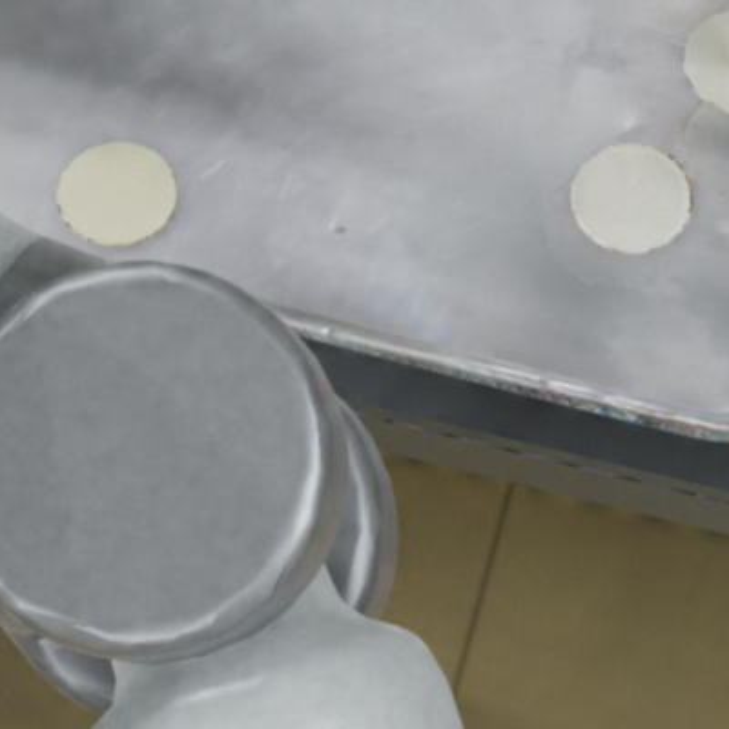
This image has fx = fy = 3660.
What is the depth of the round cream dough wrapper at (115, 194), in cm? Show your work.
Real size ≈ 4.5 cm
Edges: (56, 194), (178, 194)
Size in pixels = 178 - 56 = 122 px
Depth = focal length × real size / size in pixels = 3660 × 4.5 / 122 = 135.0 cm
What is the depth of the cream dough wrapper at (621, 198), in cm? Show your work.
Real size ≈ 4.4 cm
Edges: (572, 198), (692, 198)
Size in pixels = 692 - 572 = 120 px
Depth = focal length × real size / size in pixels = 3660 × 4.4 / 120 = 134.2 cm
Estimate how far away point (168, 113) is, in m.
1.369
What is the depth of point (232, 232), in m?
1.346
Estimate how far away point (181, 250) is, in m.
1.342
